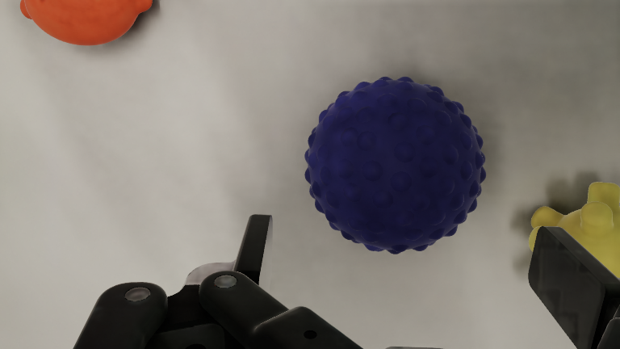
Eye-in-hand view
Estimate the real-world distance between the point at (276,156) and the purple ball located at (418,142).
0.107 meters

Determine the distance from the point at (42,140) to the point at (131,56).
0.077 meters

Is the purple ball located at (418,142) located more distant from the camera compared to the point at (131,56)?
no

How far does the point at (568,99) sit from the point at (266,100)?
0.167 meters

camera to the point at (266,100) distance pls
0.275 meters

